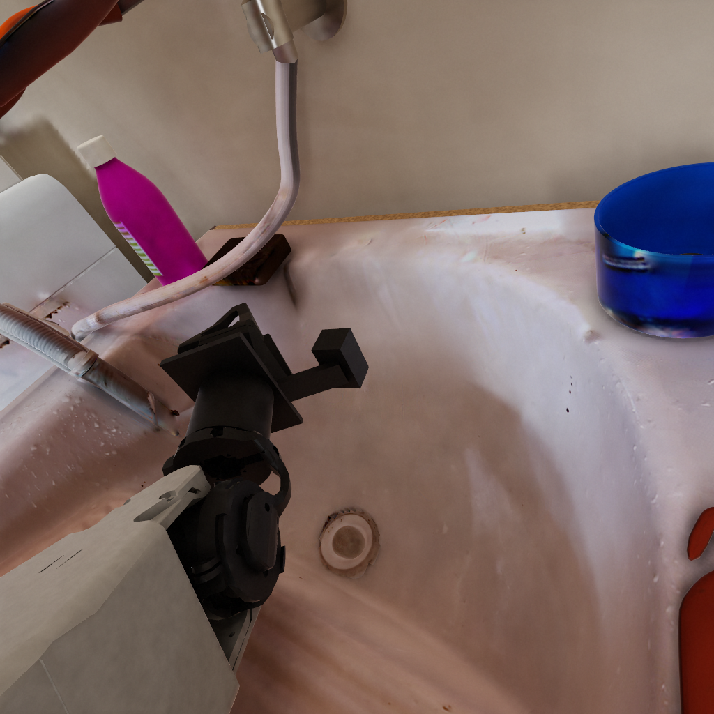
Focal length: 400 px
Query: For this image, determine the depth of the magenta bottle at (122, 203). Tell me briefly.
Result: Roughly 42.3 cm from the viewpoint.
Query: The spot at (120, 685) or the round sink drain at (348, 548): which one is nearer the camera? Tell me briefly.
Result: The closer one is the spot at (120, 685).
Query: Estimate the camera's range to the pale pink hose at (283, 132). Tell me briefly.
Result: Roughly 35.9 cm.
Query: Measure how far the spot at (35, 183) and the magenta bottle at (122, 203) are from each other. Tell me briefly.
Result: Around 23.9 cm.
